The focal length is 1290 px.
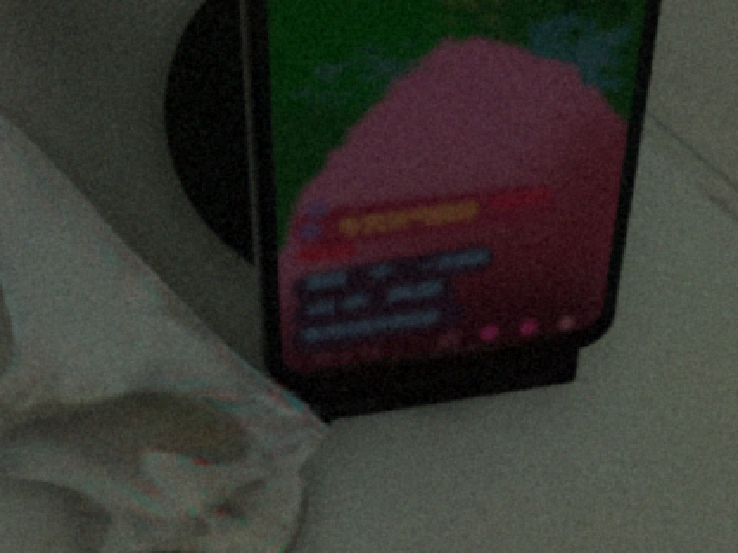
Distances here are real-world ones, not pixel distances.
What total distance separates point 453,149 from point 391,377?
0.188ft

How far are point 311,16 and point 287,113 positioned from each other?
0.019m

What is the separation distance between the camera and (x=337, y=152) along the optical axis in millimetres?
245

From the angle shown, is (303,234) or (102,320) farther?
(102,320)

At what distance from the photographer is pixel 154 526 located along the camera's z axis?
277 millimetres

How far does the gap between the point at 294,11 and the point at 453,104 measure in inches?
1.48

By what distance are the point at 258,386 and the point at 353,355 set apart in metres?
0.021

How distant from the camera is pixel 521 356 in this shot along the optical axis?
28.8 cm

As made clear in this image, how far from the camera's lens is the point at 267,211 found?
24.9 cm

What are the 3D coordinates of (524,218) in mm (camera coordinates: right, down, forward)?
(32, -12, 265)

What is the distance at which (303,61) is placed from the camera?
23.2 centimetres

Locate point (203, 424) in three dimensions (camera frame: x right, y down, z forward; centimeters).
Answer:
(-3.6, 3.2, 27.6)

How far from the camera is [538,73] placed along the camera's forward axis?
24.6 centimetres

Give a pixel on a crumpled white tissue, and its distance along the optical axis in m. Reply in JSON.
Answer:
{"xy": [80, 393], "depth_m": 0.274}

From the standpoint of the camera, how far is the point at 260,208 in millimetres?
248

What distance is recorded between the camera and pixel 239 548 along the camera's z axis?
29.0 cm

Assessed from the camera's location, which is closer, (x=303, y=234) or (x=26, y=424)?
(x=303, y=234)

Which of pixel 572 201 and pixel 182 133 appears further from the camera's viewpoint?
pixel 182 133
